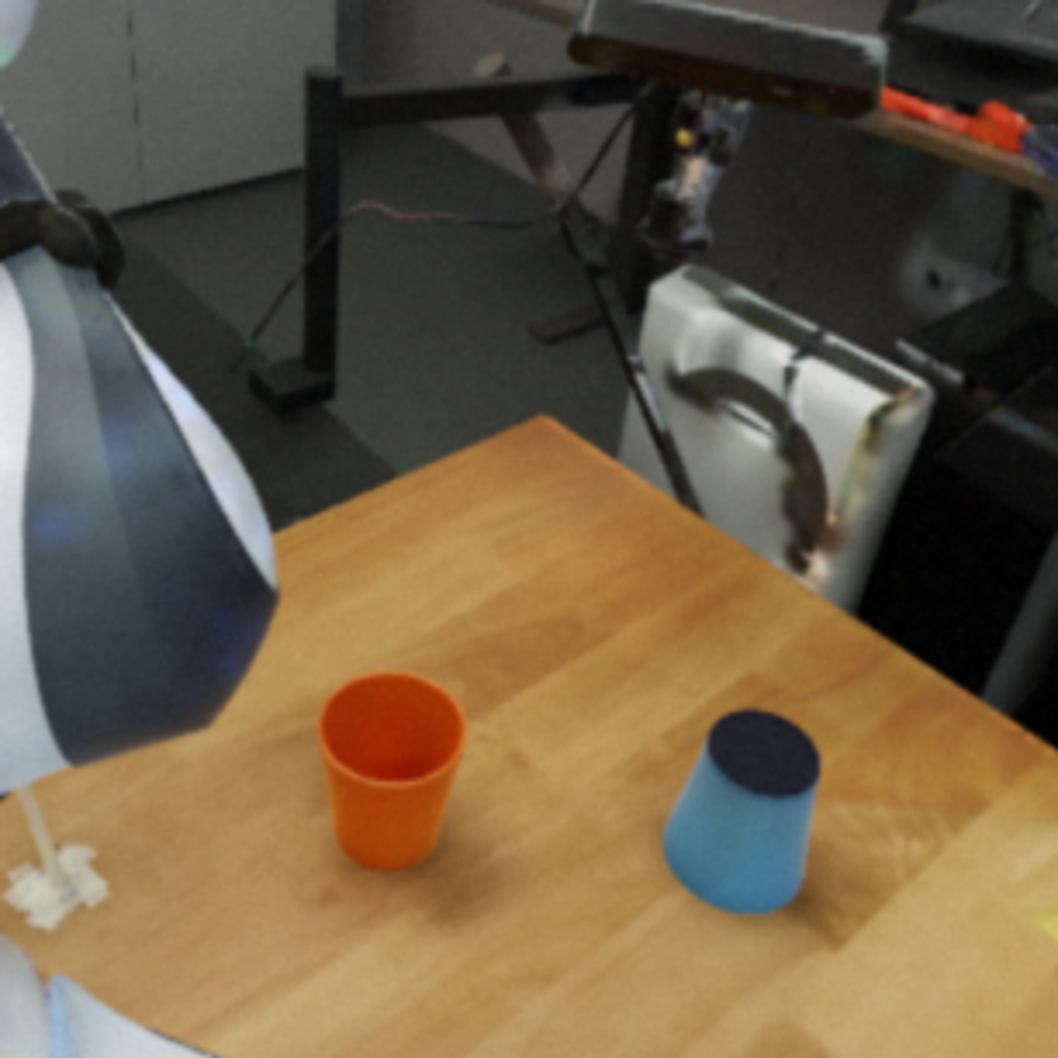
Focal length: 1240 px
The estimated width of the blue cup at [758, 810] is 6.9 cm.
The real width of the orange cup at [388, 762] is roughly 6.6 cm.
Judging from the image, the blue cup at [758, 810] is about 10.6 cm long.
